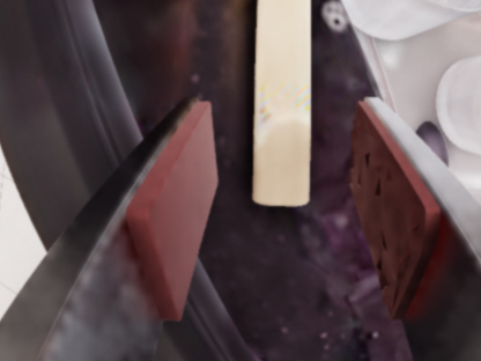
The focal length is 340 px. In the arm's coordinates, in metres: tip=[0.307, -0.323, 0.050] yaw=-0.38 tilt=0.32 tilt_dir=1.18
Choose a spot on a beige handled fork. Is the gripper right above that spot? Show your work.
Beige handled fork: at (290, 155)
Where the gripper would land: (281, 136)
Gap right in the picture ≈ 0.003 m
Gap up in the picture ≈ -0.007 m
Picture right, in the arm's axes = (cos(yaw), sin(yaw)) = (cos(-0.38), sin(-0.38)) = (0.929, -0.371)
Picture up, in the arm's axes = (-sin(yaw), cos(yaw)) = (0.371, 0.929)
Move = gap right * picture right + gap up * picture up = 0.003 * (0.929, -0.371) + (-0.007) * (0.371, 0.929) = (0.000, -0.008) m
Target = tip + move = (0.307, -0.323) + (0.000, -0.008) = (0.307, -0.331) m
Length of the move = sqrt(0.000^2 + (-0.008)^2) = 0.008 m
Lined up (within 0.02 m)? 0.008 < 0.02, so yes
